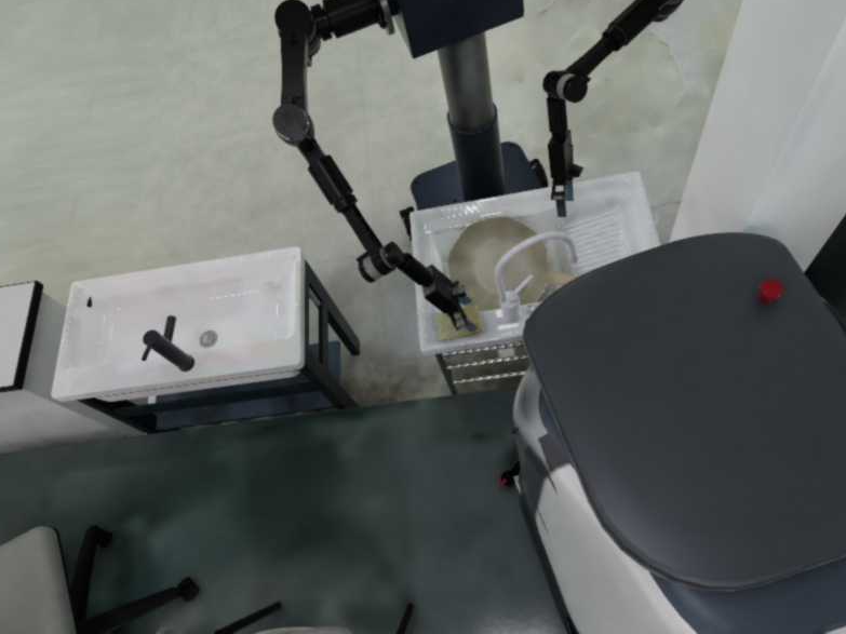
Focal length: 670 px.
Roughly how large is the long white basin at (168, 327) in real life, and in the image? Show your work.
Actual span ≈ 94.4 cm
Edges: (57, 361), (348, 324)
Span in pixels = √((348 − 57)² + (361 − 324)²) = 293 px
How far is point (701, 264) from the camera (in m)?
1.263
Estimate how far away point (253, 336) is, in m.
2.135
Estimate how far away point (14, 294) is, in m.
2.199
